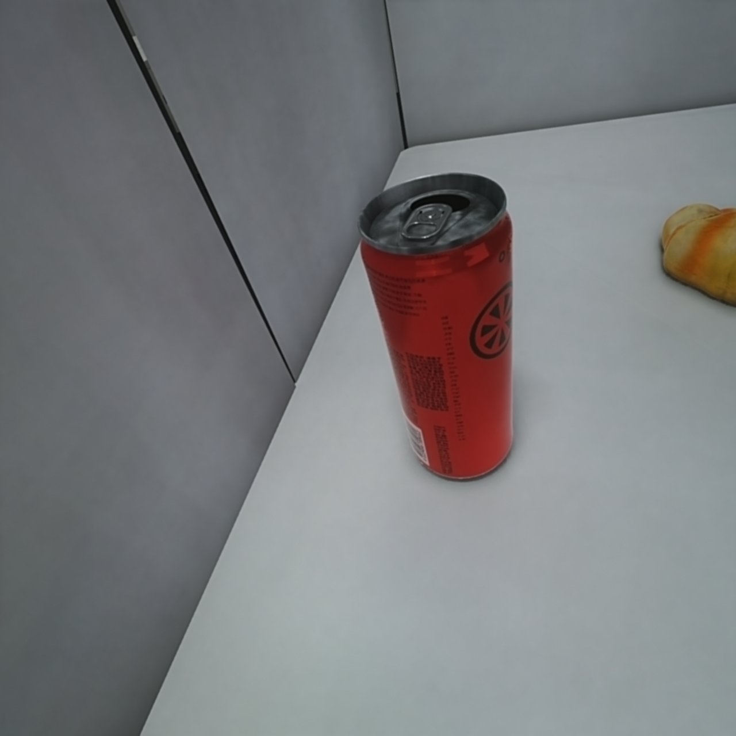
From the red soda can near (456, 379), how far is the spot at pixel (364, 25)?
~41.9 cm
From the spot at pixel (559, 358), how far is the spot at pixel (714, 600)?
~14.9 cm
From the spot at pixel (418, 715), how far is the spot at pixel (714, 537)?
~15.0 cm
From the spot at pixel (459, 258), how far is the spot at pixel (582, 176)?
~37.2 cm
